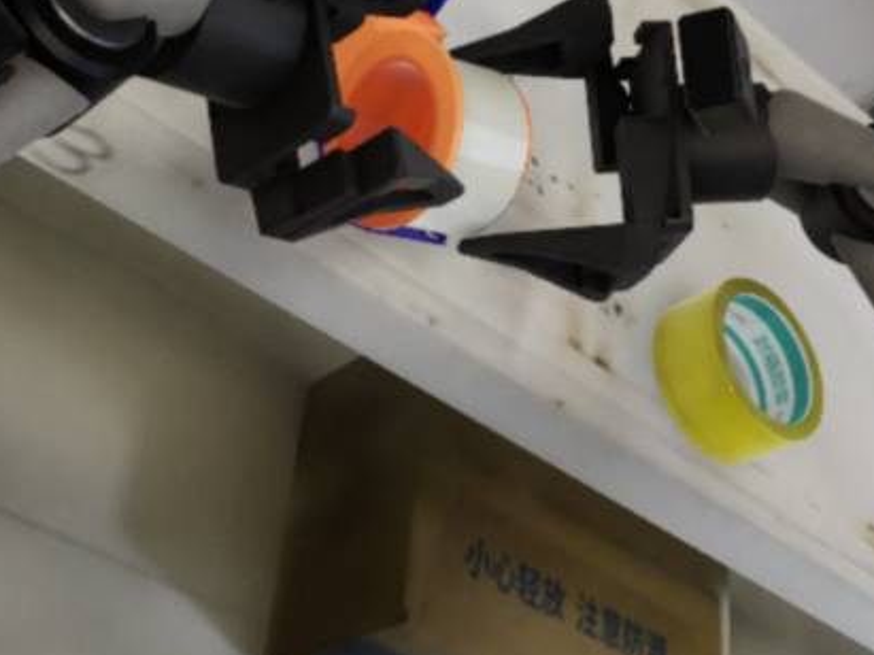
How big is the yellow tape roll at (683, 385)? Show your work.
Physical size: about 9.3 cm
Edge pixels: (705, 291), (769, 452)
Size in pixels = sqrt((769 - 705)^2 + (452 - 291)^2) = 173 px
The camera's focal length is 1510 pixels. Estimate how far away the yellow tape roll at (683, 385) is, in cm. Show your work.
Distance from the camera = focal length * physical size / size in pixels = 1510 * 9.3 / 173 = 81.2 cm
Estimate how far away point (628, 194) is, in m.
0.678
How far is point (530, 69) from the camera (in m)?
0.736
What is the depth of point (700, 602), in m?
1.290
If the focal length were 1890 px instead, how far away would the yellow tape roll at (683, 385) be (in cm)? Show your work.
Distance from the camera = focal length * physical size / size in pixels = 1890 * 9.3 / 173 = 101.6 cm
